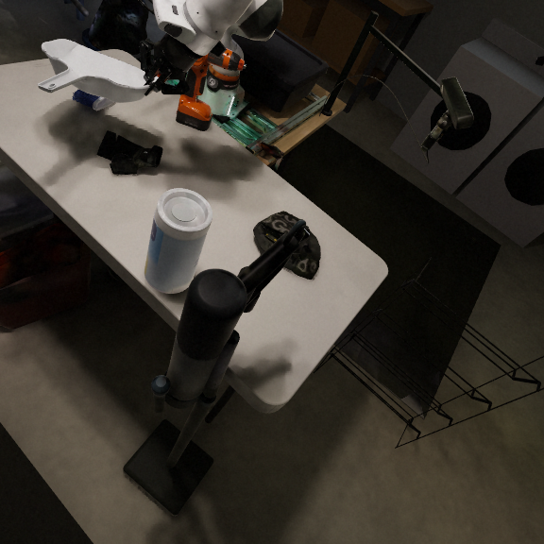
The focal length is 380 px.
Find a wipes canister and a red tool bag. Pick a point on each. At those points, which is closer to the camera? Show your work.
Wipes canister: pixel (166, 252), depth: about 73.4 cm
Red tool bag: pixel (26, 282), depth: about 134.4 cm
Comparison: 73.4 < 134.4
Answer: wipes canister
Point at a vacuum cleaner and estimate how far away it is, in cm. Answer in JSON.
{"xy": [208, 298], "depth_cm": 49.8}
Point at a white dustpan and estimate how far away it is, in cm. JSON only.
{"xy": [81, 59], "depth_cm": 92.6}
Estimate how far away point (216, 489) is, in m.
1.43
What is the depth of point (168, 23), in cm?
69.5
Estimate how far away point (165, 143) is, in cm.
113.6
